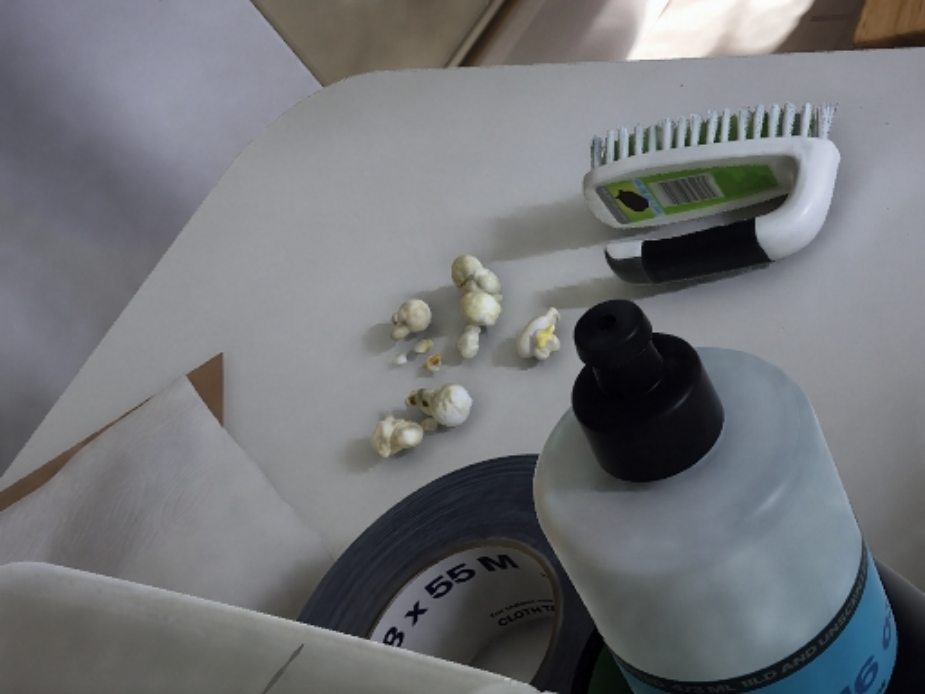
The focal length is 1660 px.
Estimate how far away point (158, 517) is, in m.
0.746
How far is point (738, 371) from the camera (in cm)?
34.7
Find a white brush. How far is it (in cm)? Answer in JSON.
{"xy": [629, 187], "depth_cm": 67.7}
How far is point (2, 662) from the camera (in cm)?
20.4
